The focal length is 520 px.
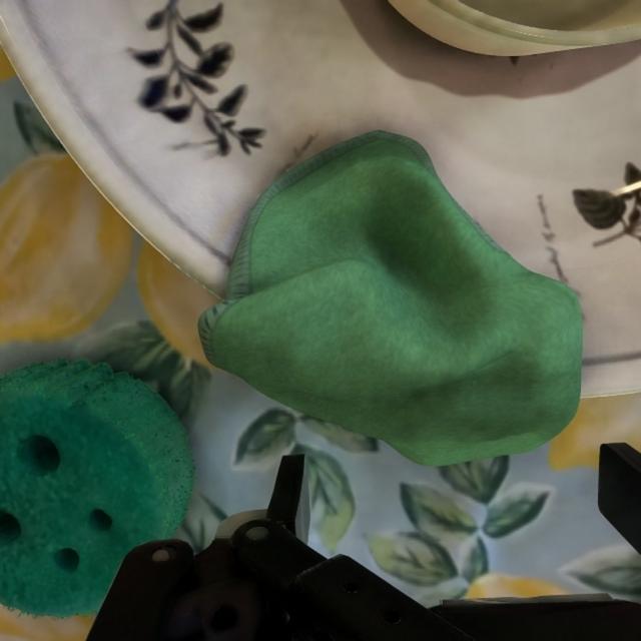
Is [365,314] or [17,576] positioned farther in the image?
[17,576]

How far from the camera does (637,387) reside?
14.8 cm

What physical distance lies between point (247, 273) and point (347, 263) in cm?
2.8

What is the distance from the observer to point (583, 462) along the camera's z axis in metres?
0.23

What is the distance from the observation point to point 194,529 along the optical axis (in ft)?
0.79

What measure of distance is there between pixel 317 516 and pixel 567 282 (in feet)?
0.48

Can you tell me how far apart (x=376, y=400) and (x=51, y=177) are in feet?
0.54

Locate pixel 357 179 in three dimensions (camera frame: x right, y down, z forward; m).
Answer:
(0.011, -0.044, 0.162)

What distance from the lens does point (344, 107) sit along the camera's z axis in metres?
0.19

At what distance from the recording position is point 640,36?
12.7 cm

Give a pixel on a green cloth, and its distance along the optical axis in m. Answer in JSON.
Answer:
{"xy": [427, 321], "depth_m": 0.146}

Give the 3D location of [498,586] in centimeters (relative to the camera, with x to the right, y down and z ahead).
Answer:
(8.2, 12.3, 23.9)

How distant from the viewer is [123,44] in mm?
163

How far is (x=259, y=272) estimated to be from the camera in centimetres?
14.4

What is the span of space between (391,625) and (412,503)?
0.543 feet

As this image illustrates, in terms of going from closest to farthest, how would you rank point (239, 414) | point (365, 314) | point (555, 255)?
1. point (365, 314)
2. point (555, 255)
3. point (239, 414)

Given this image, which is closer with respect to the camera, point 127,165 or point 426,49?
point 127,165

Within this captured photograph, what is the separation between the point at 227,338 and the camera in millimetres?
136
